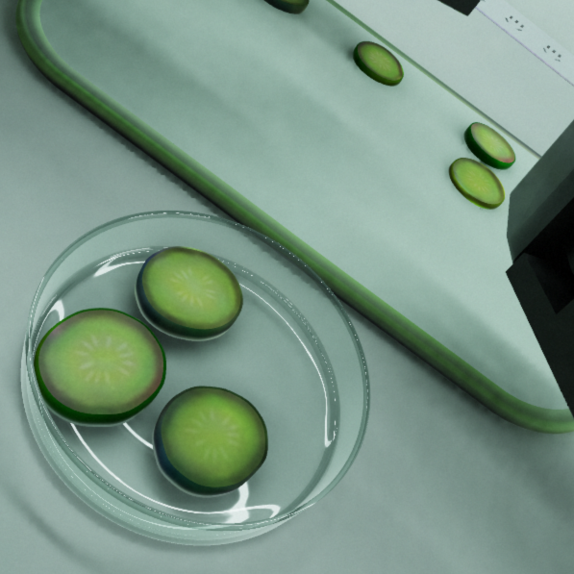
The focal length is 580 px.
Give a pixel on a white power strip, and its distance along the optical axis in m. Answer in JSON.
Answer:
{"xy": [501, 17], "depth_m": 0.512}

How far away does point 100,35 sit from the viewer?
24.1 centimetres

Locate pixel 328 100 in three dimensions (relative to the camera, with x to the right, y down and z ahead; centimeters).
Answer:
(2.0, -9.2, 29.0)

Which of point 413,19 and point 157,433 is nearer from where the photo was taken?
point 157,433

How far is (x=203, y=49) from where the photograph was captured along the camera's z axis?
0.878 feet

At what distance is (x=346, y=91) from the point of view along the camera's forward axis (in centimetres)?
30.3

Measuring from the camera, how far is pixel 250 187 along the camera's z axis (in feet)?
0.740

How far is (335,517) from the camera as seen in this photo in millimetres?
167

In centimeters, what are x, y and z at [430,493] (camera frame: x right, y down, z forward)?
(4.6, 6.6, 18.7)

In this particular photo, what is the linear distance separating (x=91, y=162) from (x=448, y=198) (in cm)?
16.7

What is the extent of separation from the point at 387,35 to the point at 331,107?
0.133 metres

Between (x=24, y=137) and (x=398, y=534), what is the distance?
17.7 cm

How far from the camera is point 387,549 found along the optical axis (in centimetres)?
16.9

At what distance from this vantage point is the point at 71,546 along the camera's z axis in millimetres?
134

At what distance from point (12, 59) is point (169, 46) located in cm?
6.7

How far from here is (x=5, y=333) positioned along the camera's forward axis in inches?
6.19

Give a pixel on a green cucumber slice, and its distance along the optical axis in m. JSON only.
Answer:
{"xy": [486, 186], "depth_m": 0.301}

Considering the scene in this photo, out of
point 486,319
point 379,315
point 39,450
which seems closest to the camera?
point 39,450

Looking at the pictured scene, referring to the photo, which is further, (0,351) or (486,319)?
(486,319)
